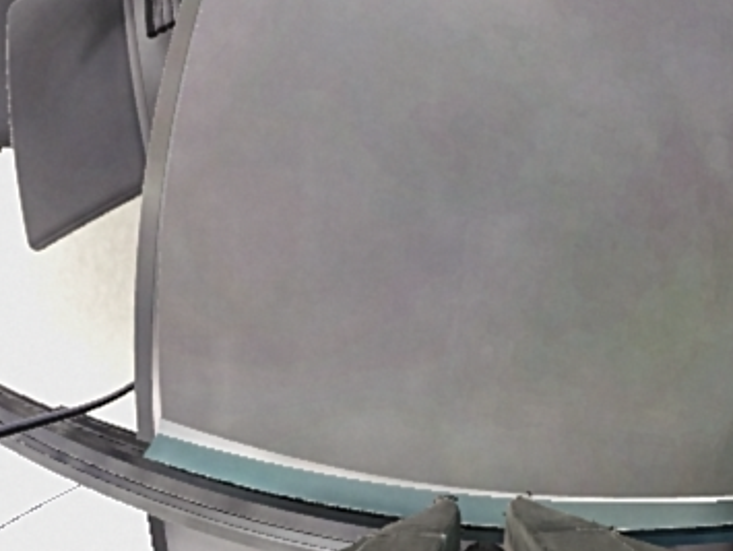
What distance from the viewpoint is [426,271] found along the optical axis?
15.4cm

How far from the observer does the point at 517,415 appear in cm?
15.2

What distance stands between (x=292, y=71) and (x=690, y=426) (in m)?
0.183

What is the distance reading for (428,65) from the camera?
0.150m

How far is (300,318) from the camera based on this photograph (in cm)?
16.4

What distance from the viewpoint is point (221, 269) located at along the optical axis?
0.168 metres

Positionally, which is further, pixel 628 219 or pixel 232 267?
pixel 232 267

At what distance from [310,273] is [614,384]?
0.105 m

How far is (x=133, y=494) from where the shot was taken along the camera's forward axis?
0.538 ft

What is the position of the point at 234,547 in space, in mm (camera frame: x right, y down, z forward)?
(-58, 109, 179)

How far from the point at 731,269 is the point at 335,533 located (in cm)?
15.7

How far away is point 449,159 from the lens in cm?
15.0

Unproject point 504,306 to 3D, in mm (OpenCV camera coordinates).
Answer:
(42, 10, 150)

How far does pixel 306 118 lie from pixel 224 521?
141mm

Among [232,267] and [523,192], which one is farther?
[232,267]

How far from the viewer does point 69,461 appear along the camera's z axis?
0.175 meters

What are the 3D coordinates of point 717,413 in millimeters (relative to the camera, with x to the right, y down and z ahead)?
(118, 50, 138)

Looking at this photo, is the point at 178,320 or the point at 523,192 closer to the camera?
the point at 523,192

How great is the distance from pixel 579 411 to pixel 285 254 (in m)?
0.108

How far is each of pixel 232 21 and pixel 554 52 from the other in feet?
0.372

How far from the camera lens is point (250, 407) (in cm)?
17.0
